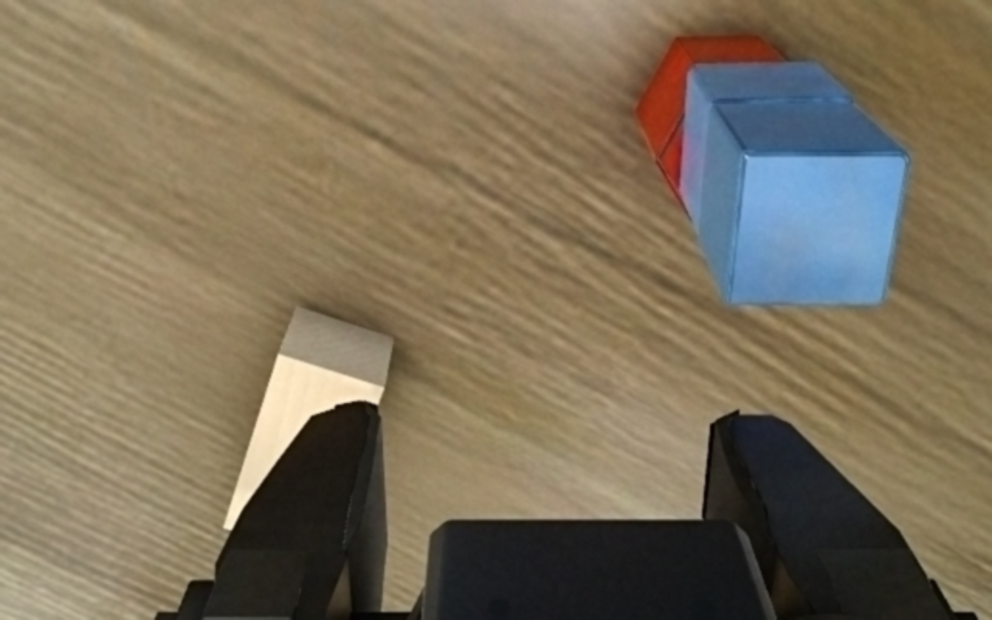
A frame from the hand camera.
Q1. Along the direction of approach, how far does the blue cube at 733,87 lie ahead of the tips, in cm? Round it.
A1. 7 cm

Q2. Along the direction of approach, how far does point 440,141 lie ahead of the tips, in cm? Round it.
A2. 14 cm

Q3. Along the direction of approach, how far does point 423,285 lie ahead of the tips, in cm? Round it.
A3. 14 cm

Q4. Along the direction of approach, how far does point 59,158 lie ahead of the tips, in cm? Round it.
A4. 14 cm

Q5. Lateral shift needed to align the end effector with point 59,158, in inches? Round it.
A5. 5 in left

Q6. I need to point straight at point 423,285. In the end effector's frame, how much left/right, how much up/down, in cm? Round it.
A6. 3 cm left, 3 cm down

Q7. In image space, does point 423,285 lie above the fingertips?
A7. yes

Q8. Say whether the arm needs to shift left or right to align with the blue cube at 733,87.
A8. right

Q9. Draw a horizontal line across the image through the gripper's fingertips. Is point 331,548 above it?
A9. no

